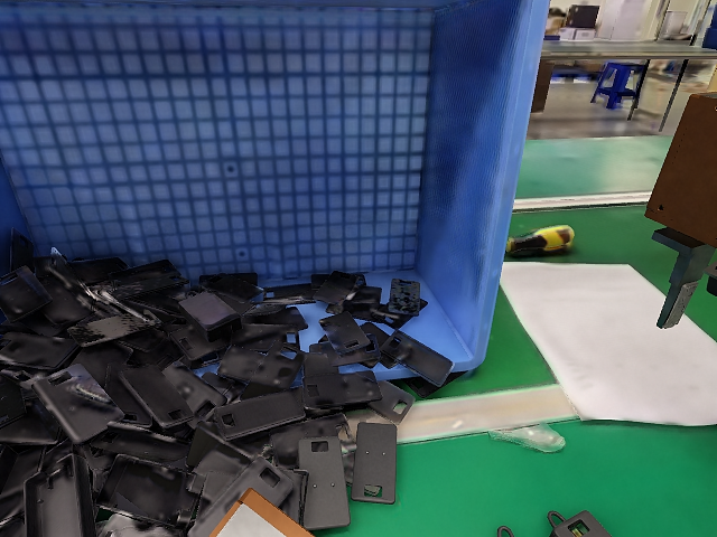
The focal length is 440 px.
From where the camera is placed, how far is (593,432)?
0.399m

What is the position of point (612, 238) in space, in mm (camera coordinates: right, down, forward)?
(418, -49, 729)

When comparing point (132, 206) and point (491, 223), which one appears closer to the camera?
point (491, 223)

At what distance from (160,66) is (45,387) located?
0.302 metres

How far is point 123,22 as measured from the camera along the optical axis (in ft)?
1.326

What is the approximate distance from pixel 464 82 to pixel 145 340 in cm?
36.5

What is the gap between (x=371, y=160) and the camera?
0.504 meters

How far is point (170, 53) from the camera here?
0.422 m

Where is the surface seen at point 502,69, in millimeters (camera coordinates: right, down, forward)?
(109, -150, 334)

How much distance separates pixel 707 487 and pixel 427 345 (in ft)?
0.826

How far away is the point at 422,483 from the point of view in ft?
1.163

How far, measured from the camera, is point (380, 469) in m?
0.358

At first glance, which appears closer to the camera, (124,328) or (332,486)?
(332,486)

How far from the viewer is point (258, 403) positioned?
369 millimetres

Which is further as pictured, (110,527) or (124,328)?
(124,328)

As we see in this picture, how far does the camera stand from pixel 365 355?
0.424 metres

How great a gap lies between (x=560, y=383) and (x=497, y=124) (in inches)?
10.38
